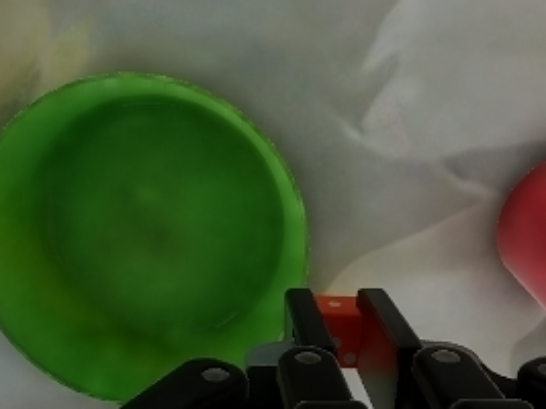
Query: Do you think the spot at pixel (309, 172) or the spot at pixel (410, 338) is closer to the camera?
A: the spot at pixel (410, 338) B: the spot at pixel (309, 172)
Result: A: the spot at pixel (410, 338)
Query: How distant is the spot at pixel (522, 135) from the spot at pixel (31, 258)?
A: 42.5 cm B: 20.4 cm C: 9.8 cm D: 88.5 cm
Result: B: 20.4 cm
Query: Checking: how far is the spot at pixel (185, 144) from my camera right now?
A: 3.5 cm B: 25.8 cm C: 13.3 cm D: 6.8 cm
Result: B: 25.8 cm
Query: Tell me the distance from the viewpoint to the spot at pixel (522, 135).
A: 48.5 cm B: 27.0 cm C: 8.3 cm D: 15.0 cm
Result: B: 27.0 cm
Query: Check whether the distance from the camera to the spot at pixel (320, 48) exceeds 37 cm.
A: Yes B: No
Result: B: No
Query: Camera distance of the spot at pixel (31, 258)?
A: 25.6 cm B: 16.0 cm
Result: A: 25.6 cm
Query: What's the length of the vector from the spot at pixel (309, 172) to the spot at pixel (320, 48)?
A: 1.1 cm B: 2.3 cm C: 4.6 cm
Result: C: 4.6 cm
